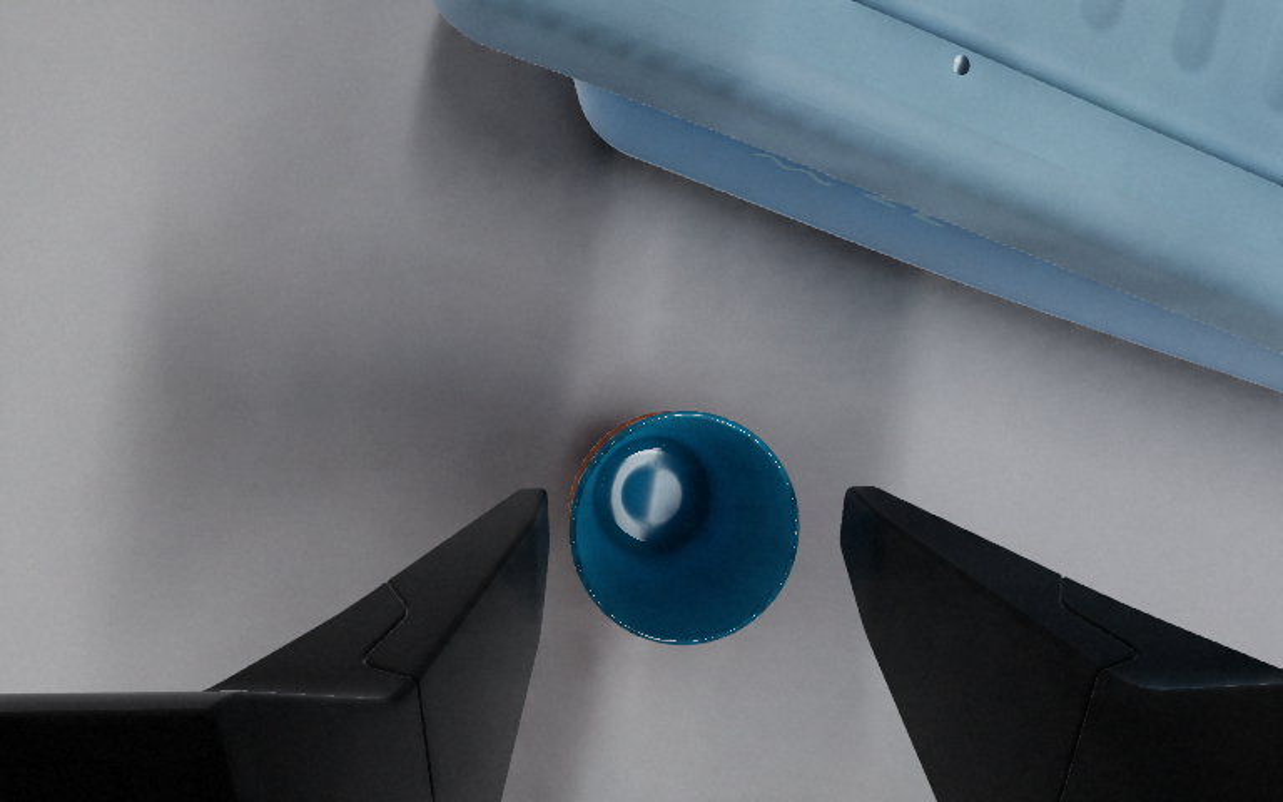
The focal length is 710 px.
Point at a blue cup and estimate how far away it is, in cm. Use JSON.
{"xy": [650, 493], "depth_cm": 17.5}
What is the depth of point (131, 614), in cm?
18.2
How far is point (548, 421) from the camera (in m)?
0.194
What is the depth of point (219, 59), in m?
0.187
